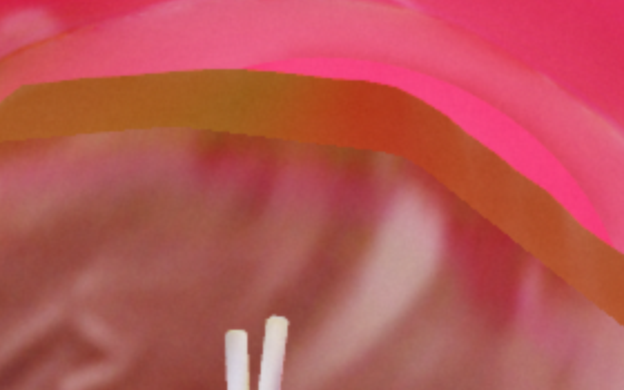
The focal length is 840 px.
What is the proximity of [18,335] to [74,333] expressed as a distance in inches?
0.40

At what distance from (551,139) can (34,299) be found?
0.528 ft

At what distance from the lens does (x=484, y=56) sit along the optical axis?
8.34 inches

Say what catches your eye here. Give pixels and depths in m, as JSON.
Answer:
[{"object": "short white tube", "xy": [235, 351], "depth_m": 0.136}]

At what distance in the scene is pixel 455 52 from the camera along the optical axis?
0.22 metres

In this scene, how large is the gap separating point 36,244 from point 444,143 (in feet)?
0.25

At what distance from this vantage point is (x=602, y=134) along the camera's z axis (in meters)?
0.21

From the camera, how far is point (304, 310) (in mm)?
139

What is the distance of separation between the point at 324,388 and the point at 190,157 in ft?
0.15

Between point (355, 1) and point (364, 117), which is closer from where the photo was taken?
point (364, 117)

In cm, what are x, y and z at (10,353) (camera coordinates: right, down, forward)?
(-5.2, 2.7, 13.9)

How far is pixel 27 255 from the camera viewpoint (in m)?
0.14

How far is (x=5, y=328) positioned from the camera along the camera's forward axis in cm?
13.8

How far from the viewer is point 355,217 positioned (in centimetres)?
14.2

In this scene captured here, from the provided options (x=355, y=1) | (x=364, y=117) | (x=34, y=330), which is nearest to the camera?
(x=34, y=330)

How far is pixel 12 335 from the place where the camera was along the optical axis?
13.9 centimetres

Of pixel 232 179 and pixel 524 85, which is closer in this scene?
pixel 232 179

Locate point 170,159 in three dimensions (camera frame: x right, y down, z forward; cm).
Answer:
(-2.4, -0.6, 14.6)
